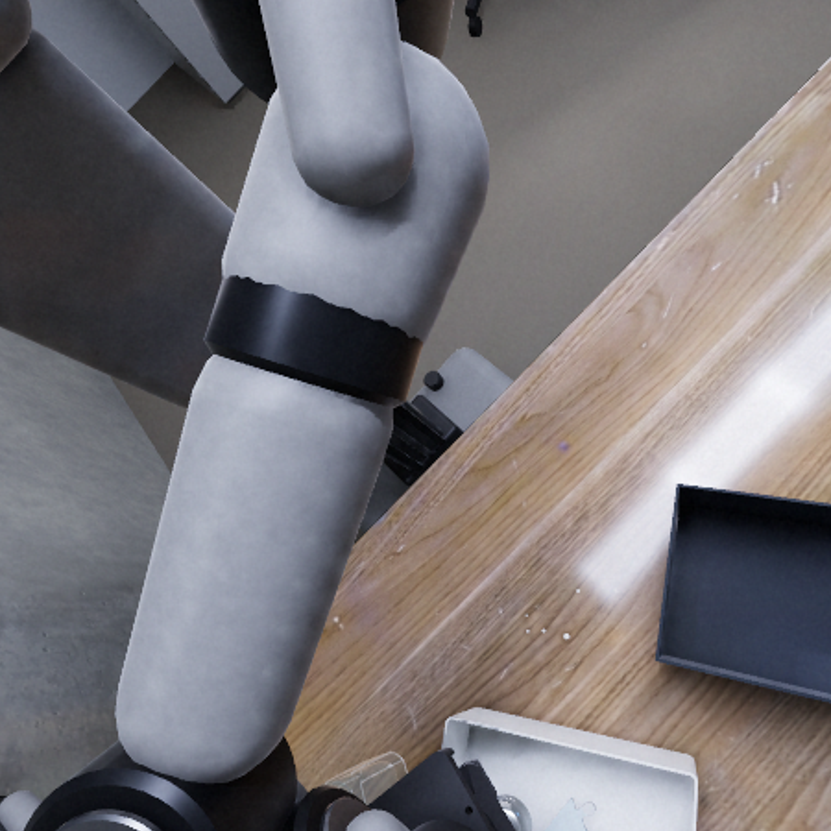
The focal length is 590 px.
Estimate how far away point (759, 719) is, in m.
0.403
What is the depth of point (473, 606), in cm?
49.0
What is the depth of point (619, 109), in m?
1.664
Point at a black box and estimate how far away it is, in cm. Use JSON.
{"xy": [745, 553], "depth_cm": 43.0}
